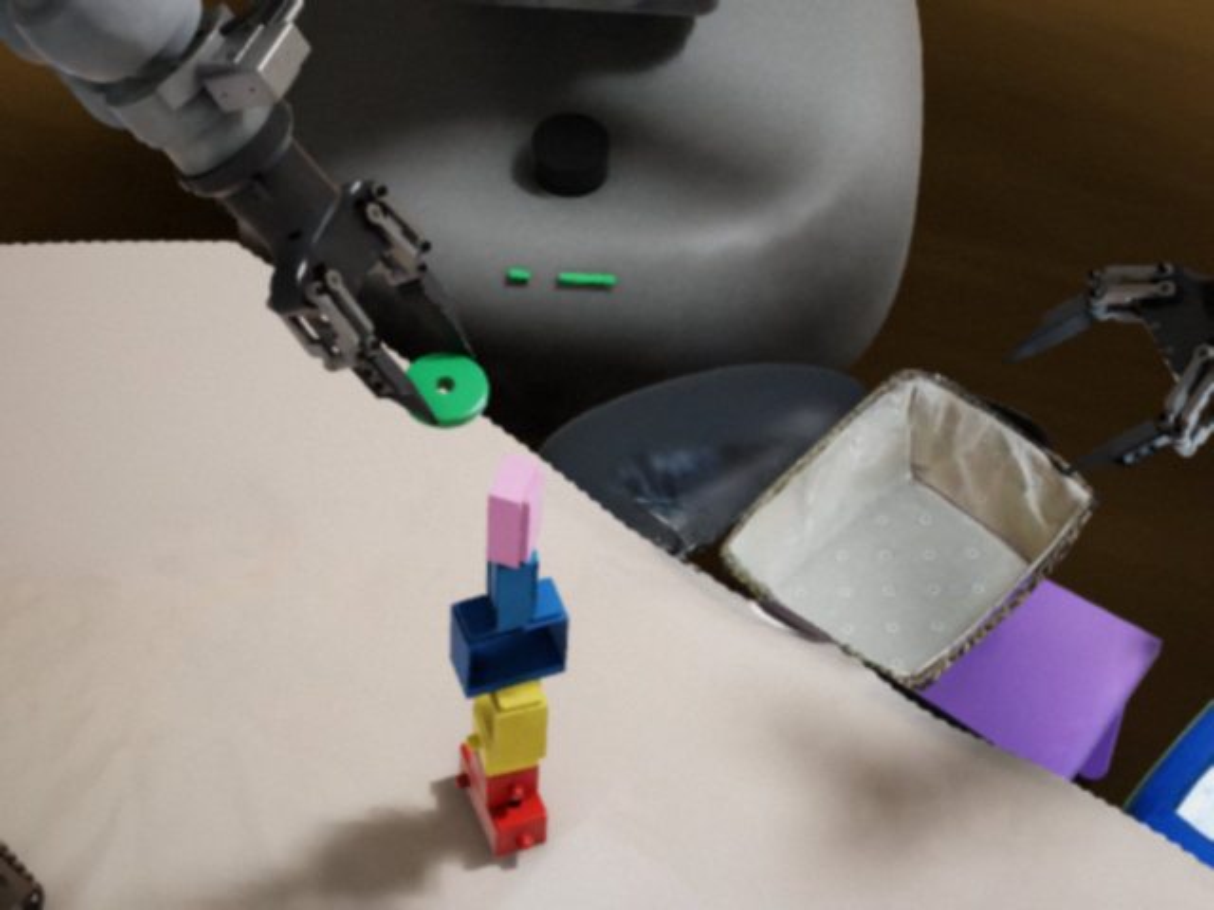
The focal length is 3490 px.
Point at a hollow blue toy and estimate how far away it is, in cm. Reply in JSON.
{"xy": [490, 656], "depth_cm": 210.6}
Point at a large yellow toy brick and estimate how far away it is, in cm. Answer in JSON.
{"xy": [505, 708], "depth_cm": 209.5}
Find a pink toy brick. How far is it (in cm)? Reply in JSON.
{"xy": [509, 526], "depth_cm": 197.4}
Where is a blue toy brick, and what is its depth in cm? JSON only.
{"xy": [499, 582], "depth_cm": 201.5}
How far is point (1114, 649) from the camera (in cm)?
252.7
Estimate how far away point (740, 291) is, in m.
2.651
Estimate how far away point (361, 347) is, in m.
1.885
